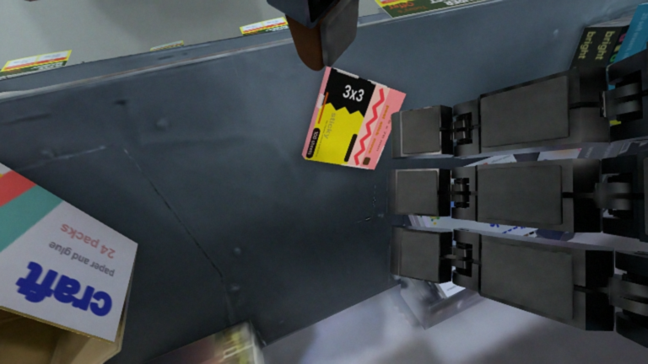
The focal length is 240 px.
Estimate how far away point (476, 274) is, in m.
0.130
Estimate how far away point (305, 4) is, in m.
0.080
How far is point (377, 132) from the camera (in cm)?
23.1
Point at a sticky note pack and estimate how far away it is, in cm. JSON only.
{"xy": [337, 125], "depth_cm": 21.3}
